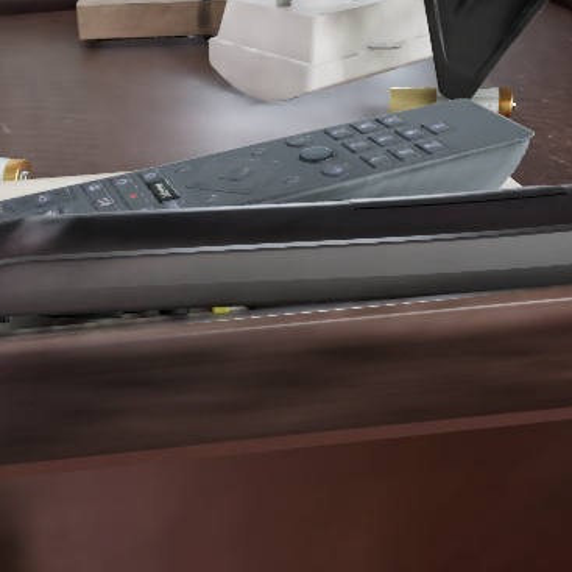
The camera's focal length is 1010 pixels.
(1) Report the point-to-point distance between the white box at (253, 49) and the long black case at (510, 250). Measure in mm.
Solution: 249 millimetres
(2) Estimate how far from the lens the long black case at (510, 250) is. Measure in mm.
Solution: 246 millimetres
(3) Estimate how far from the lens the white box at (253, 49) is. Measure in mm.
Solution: 464 millimetres
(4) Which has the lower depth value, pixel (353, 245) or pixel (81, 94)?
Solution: Pixel (353, 245)
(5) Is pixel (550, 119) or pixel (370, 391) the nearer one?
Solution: Pixel (370, 391)
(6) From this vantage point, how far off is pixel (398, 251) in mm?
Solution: 241 millimetres
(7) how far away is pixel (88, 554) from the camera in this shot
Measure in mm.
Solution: 285 millimetres
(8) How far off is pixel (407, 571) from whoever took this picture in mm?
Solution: 315 millimetres
